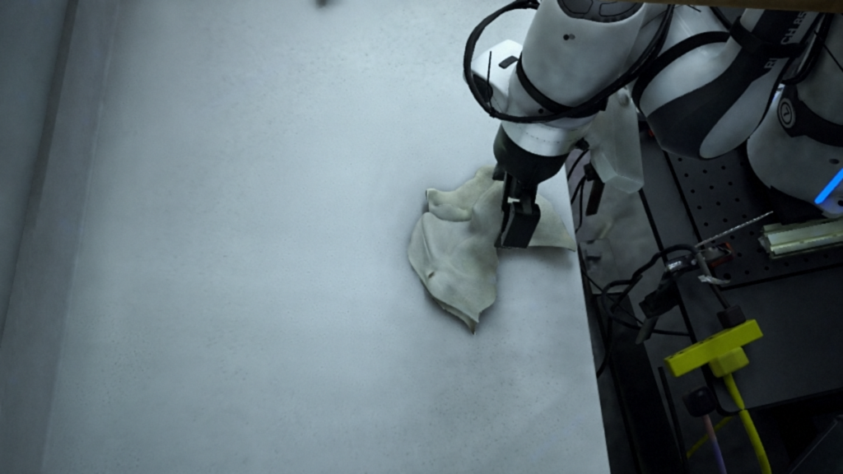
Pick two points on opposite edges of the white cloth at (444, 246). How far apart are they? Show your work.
Actual span ≈ 10.9 cm
Edges: (408, 244), (496, 250)
Span in the image = sqrt((496 - 408)^2 + (250 - 244)^2) = 88 px
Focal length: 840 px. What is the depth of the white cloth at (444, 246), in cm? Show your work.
Depth = focal length * actual span / span in the image = 840 * 10.9 / 88 = 104.0 cm
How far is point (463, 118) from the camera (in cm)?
111.4
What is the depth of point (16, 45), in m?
0.974
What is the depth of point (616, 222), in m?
1.996
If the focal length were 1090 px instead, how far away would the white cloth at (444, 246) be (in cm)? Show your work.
Depth = focal length * actual span / span in the image = 1090 * 10.9 / 88 = 135.0 cm
